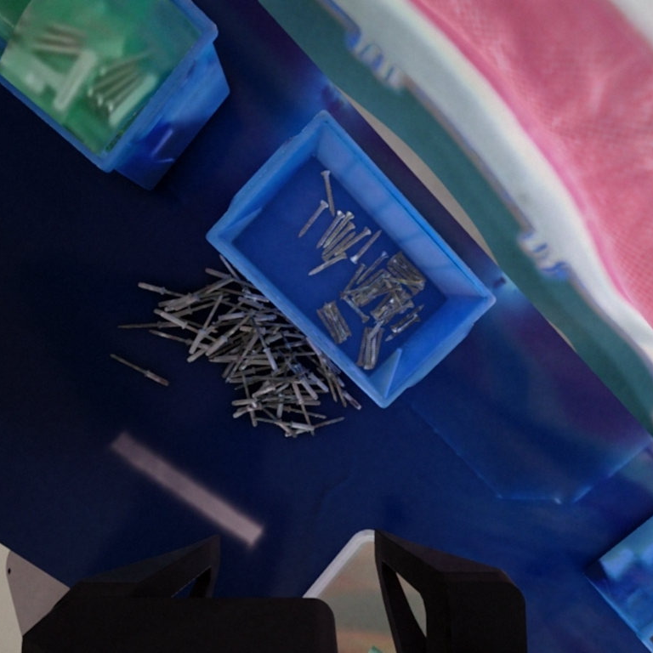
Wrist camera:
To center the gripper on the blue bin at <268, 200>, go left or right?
left

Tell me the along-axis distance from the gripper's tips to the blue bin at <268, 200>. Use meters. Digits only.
0.051

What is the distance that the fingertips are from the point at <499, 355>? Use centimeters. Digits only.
19.8

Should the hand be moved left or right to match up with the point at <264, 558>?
left

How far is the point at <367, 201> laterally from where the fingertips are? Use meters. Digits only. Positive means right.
+0.045

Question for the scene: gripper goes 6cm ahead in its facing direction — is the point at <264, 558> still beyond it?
yes

